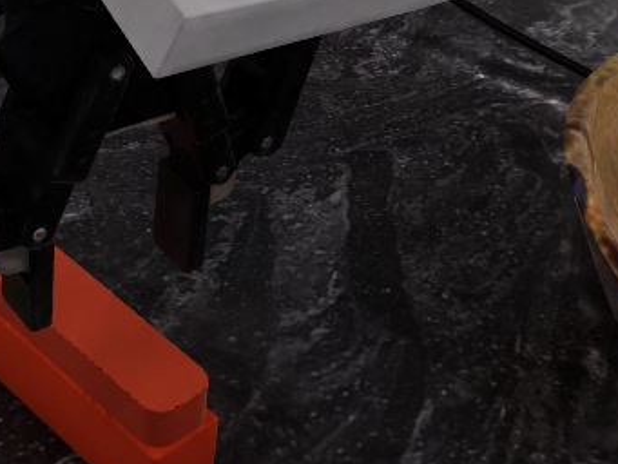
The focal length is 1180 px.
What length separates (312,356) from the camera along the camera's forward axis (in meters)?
0.54

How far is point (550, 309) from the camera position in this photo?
1.906 feet

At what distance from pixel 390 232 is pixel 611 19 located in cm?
31.4

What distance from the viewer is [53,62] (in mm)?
326

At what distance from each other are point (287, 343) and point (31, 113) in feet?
0.70

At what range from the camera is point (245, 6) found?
0.23 meters

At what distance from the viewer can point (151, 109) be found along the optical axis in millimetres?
360

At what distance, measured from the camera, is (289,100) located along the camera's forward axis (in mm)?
395

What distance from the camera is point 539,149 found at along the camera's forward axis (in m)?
0.69

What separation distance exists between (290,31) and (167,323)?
314 millimetres

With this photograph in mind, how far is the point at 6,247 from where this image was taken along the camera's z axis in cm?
36.0

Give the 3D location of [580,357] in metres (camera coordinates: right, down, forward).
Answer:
(0.131, 0.061, 0.557)

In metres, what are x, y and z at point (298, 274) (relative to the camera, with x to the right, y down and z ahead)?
(-0.005, 0.021, 0.578)
